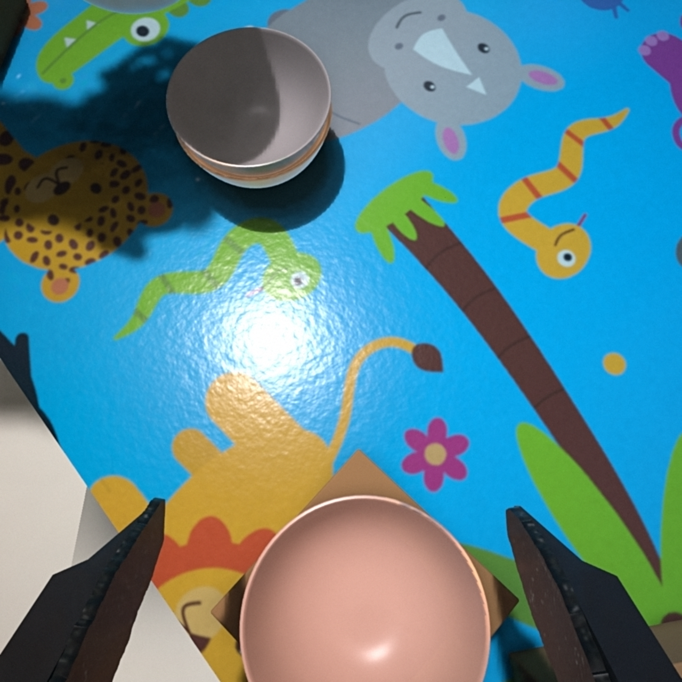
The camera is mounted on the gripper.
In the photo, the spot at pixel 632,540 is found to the right of the gripper.
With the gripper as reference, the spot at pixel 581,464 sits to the right.
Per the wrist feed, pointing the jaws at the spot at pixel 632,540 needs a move down.
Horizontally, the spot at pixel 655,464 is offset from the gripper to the right.
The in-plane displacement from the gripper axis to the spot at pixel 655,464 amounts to 151 millimetres right and 50 millimetres down.
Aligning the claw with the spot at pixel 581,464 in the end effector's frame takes 116 millimetres right and 50 millimetres down.
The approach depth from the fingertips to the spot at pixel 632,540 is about 70 millimetres.
